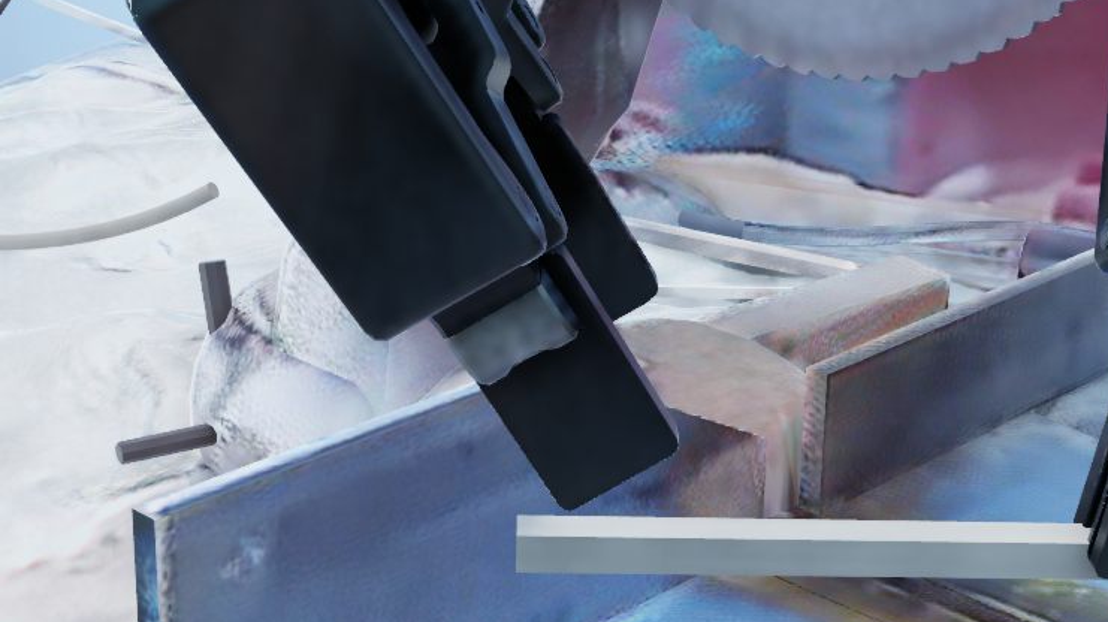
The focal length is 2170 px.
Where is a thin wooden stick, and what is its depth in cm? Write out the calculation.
Pixel: (1019, 549)
Edge pixels: (516, 544), (1086, 550)
Span in pixels = sqrt((1086 - 516)^2 + (550 - 544)^2) = 570 px
Physical span: about 9.9 cm
Depth = focal length * physical span / span in pixels = 2170 * 9.9 / 570 = 37.7 cm
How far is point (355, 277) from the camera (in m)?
0.286
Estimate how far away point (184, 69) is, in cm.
27.0
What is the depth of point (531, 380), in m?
0.323
